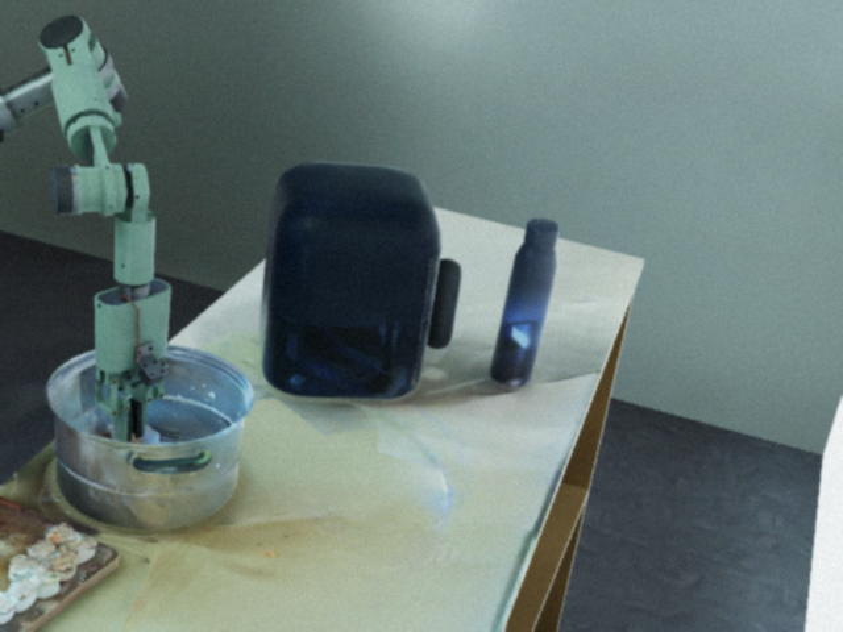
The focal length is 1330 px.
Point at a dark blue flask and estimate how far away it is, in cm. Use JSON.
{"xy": [522, 361], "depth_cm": 212.5}
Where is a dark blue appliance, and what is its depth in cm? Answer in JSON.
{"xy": [389, 302], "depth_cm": 196.9}
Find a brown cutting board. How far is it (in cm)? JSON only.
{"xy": [91, 566], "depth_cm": 159.3}
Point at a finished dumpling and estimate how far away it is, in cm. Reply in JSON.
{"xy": [41, 574], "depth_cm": 153.5}
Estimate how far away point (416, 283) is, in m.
1.97
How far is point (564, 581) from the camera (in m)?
3.02
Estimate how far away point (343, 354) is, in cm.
199.8
